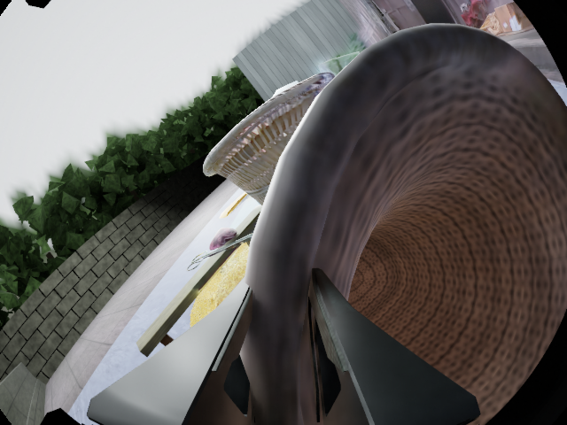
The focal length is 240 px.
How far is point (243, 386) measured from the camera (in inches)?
2.74

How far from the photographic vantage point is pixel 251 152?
0.749 meters

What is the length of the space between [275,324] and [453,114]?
202 millimetres

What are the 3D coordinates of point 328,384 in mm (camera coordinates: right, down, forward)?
(16, 62, 69)

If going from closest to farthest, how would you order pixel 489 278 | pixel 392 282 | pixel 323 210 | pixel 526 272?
pixel 323 210, pixel 526 272, pixel 489 278, pixel 392 282

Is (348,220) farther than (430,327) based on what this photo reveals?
No

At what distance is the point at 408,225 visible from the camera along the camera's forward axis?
40.3cm

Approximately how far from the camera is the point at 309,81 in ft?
2.167

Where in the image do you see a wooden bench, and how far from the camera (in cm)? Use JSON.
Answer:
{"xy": [187, 296], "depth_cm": 81.2}

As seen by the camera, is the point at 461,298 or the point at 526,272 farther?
the point at 461,298

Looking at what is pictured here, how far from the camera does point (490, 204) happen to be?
248 millimetres

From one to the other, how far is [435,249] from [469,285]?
0.101 m

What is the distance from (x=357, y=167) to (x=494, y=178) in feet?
0.814

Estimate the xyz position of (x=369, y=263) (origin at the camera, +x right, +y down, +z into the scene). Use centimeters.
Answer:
(21.0, 12.4, 54.2)

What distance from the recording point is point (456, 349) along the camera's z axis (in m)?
0.294

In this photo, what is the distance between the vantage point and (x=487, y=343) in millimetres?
253

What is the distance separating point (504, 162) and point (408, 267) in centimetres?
35.6

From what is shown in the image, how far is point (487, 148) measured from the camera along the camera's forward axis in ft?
0.612
